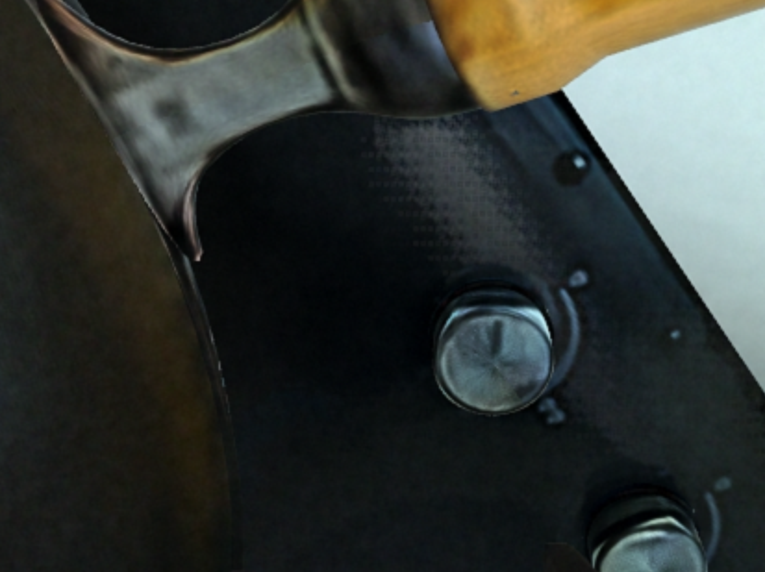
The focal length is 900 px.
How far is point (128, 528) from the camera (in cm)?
22.7
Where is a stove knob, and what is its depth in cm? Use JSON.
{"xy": [489, 358], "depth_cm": 29.6}
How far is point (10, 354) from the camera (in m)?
0.249
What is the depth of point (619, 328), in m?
0.314
